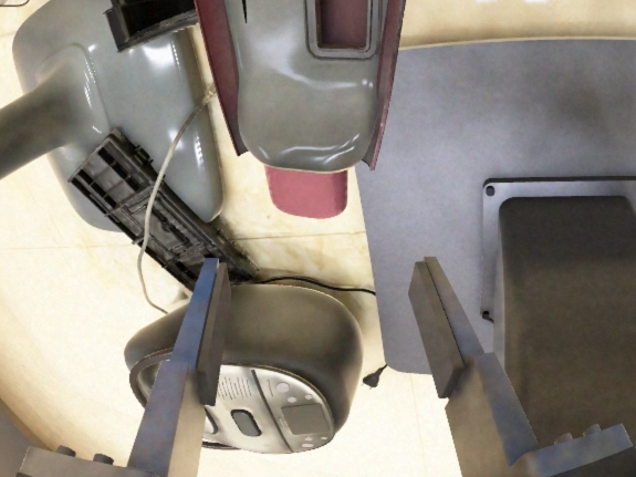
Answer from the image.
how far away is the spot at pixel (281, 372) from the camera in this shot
Maybe 18.5 inches.
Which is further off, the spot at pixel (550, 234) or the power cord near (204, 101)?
That would be the power cord near (204, 101).
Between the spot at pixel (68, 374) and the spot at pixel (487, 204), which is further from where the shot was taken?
I'd go with the spot at pixel (68, 374).
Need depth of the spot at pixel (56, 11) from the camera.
I'd estimate 17.4 inches.
